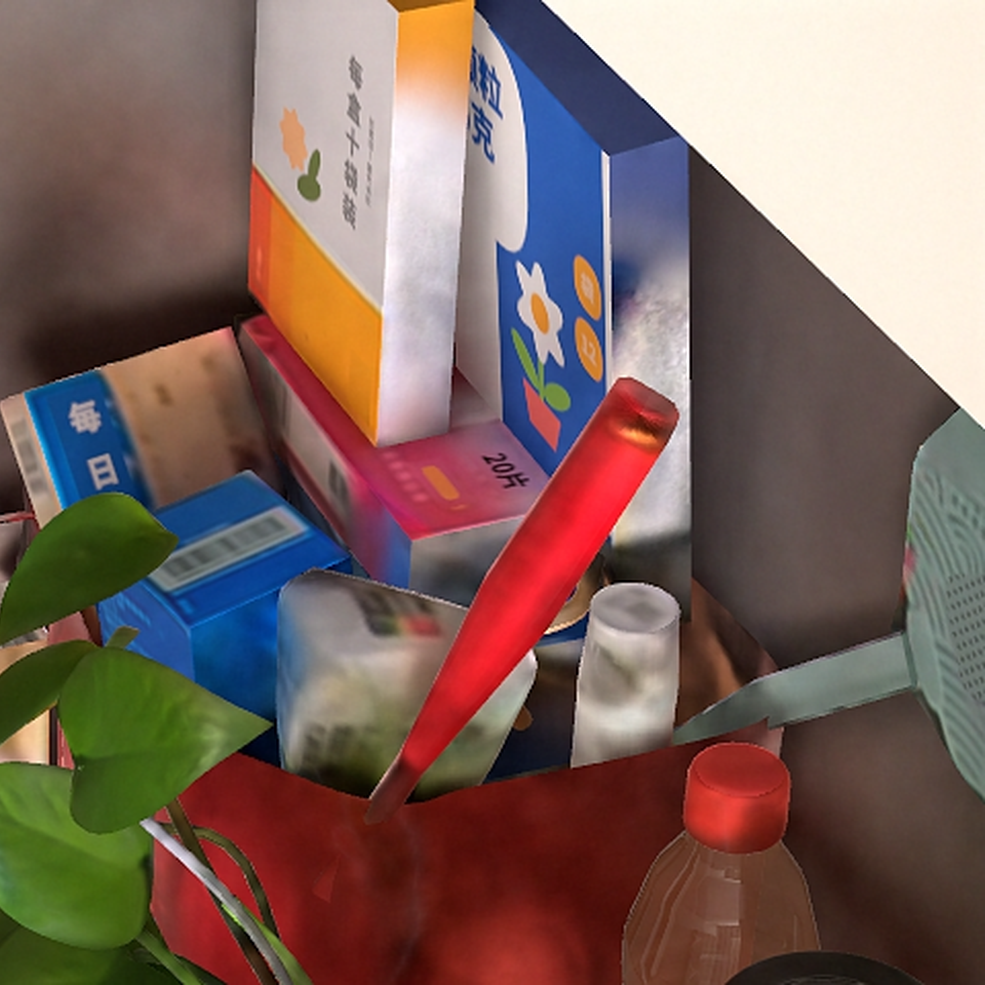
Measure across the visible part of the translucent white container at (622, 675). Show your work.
Physical span ≈ 2.8 cm
Edges: (578, 672), (678, 680)
Apparent span = sqrt((678 - 578)^2 + (680 - 672)^2) = 100 px
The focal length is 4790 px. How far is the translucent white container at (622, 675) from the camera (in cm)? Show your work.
Distance from the camera = focal length * physical span / apparent span = 4790 * 2.8 / 100 = 134.1 cm
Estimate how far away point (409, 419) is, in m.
1.405
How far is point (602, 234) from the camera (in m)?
1.302
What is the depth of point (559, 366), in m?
1.363
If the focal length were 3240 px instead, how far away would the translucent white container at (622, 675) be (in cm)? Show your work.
Distance from the camera = focal length * physical span / apparent span = 3240 * 2.8 / 100 = 90.7 cm
